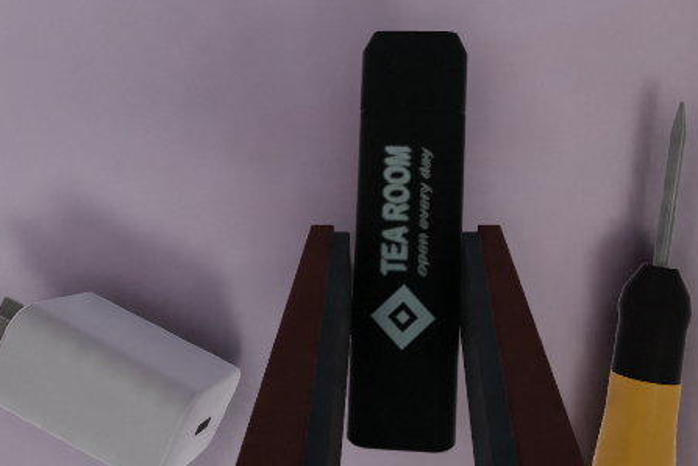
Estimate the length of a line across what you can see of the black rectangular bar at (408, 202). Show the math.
Real span ≈ 7.9 cm
Edge pixels: (401, 451), (414, 31)
Span in pixels = √((414 − 401)² + (451 − 31)²) = 420 px
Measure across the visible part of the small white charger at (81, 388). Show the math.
Real span ≈ 3.6 cm
Edge pixels: (57, 437), (123, 309)
Span in pixels = √((123 − 57)² + (437 − 309)²) = 144 px
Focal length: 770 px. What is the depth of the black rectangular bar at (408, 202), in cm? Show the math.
Depth = focal length × real span / span in pixels = 770 × 7.9 / 420 = 14.5 cm
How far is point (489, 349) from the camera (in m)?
0.115
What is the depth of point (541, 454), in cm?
9.7
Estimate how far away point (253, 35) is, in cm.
21.0
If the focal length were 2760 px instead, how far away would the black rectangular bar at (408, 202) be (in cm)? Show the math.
Depth = focal length × real span / span in pixels = 2760 × 7.9 / 420 = 51.9 cm
